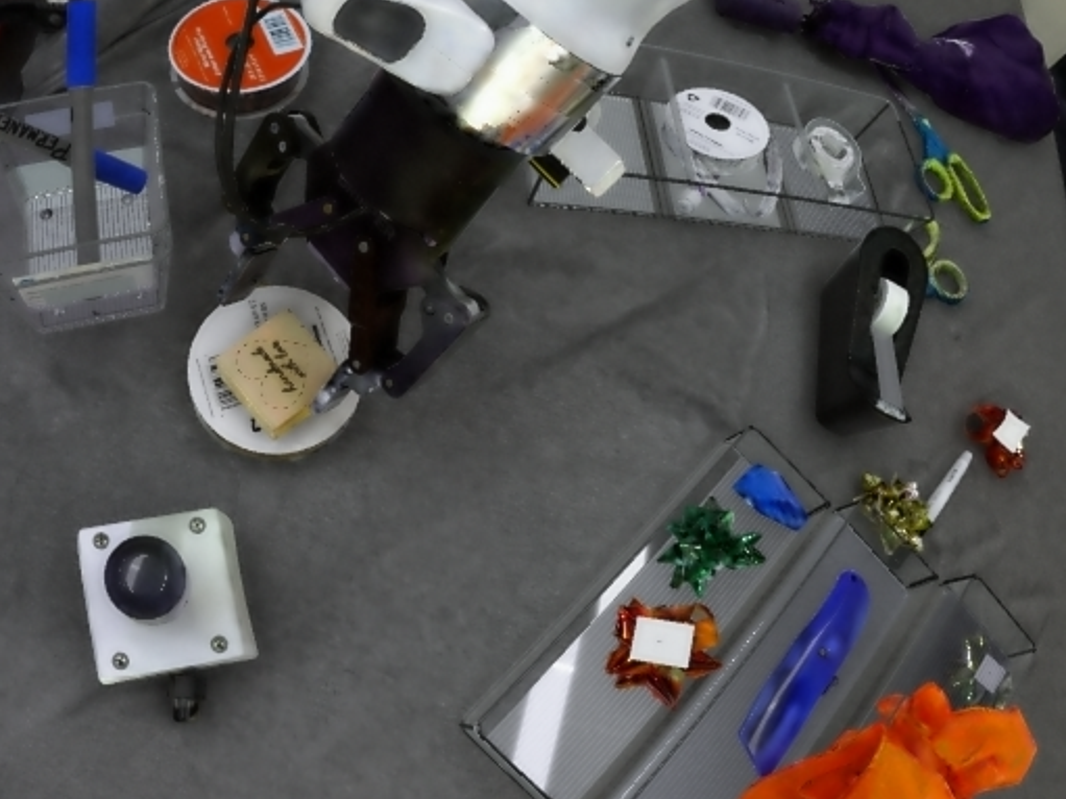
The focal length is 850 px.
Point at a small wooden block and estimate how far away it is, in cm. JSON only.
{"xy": [297, 374], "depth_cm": 42.9}
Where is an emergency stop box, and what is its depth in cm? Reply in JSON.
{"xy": [134, 568], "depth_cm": 31.2}
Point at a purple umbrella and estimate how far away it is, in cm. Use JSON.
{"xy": [952, 71], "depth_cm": 74.9}
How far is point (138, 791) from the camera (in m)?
0.366
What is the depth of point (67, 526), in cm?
40.1
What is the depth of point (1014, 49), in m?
0.757
